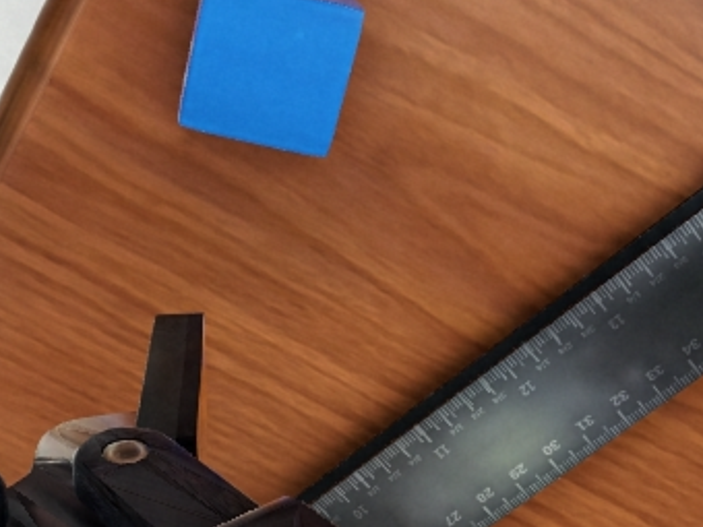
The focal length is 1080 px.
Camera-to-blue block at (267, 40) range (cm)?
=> Around 20.4cm
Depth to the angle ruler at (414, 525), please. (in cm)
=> Around 26.9cm
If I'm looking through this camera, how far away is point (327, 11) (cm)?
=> Around 20.3cm
